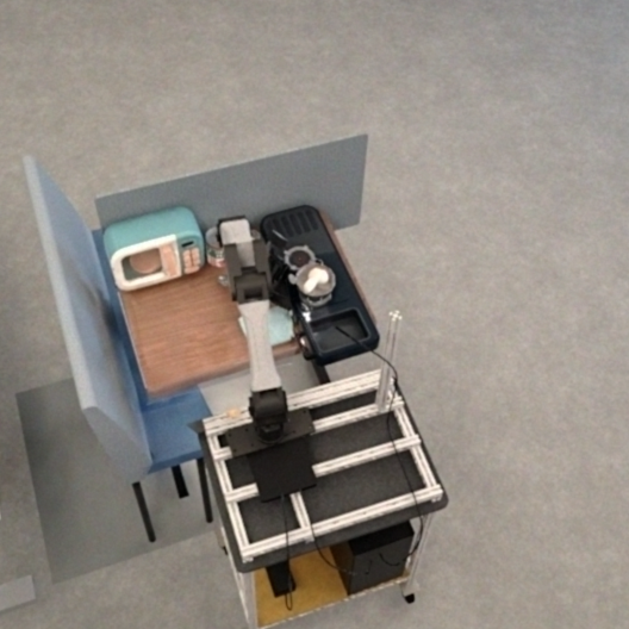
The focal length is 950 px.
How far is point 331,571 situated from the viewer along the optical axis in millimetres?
2554

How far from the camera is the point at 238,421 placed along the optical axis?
2218 millimetres

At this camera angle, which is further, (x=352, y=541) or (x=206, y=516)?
(x=206, y=516)

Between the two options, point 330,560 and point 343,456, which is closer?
point 343,456

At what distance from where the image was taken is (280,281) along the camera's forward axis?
7.588ft

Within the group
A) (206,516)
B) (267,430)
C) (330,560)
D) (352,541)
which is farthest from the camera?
(206,516)

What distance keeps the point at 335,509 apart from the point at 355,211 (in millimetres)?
894

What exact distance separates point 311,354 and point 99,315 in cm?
56.6

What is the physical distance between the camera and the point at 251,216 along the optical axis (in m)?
2.515

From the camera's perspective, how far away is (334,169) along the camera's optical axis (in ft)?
8.130

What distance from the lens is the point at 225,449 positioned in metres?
2.170

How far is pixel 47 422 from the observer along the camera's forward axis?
2.973 meters

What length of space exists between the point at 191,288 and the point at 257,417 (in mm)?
473

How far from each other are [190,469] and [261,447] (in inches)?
31.22

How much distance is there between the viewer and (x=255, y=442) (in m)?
2.169

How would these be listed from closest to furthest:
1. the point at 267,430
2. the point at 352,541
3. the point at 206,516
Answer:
the point at 267,430 → the point at 352,541 → the point at 206,516

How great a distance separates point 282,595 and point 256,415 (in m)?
0.661

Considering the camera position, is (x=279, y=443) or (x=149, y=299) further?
(x=149, y=299)

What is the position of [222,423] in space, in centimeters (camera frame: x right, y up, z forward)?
(-21.3, -25.1, 220.7)

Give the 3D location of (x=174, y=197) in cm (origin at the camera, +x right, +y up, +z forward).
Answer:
(-34.9, 29.2, 235.1)

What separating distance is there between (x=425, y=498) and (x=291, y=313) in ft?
1.843

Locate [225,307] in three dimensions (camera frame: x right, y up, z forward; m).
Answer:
(-0.224, 0.017, 2.393)

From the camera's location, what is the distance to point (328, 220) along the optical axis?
8.406 feet
